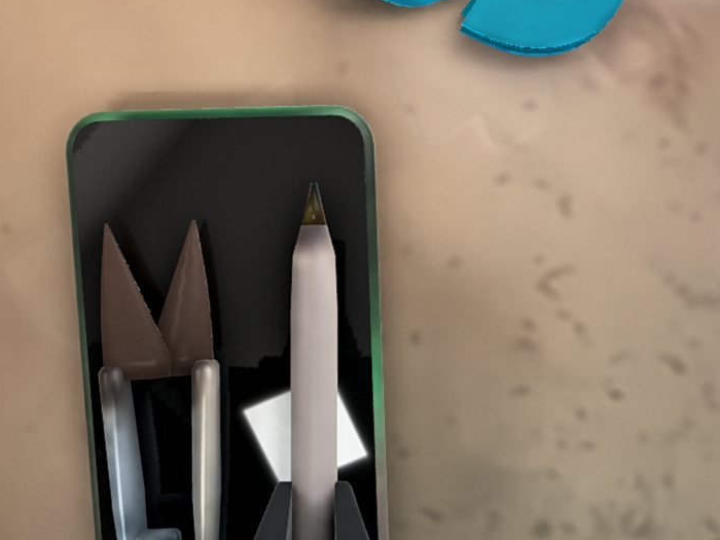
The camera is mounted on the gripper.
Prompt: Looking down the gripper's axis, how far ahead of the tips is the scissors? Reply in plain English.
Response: The remaining forward travel before the fingers are even with the scissors is 23 millimetres.

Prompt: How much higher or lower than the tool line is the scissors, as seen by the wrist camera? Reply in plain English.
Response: In the gripper's frame, the scissors's up/down displacement from the approach line is 27 millimetres up.

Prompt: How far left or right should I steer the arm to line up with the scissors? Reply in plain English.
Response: The side-to-side move that centers the gripper on the scissors is 34 millimetres left.

